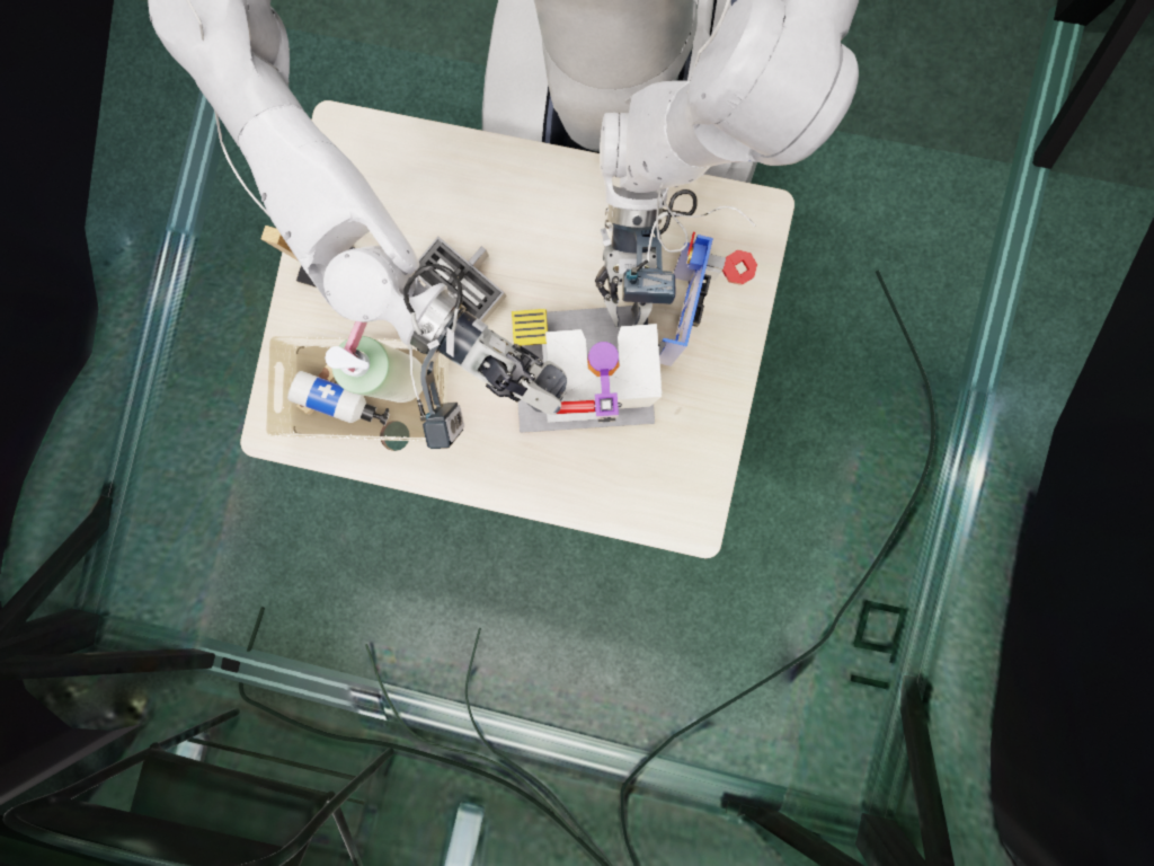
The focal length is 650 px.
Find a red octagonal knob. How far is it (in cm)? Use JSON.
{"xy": [735, 257], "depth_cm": 85.2}
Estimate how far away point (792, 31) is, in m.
0.50
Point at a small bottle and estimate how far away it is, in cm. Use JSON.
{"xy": [323, 391], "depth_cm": 100.0}
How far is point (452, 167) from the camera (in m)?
1.06
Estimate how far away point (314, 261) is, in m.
0.72
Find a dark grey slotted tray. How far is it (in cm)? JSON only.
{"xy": [484, 310], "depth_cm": 103.1}
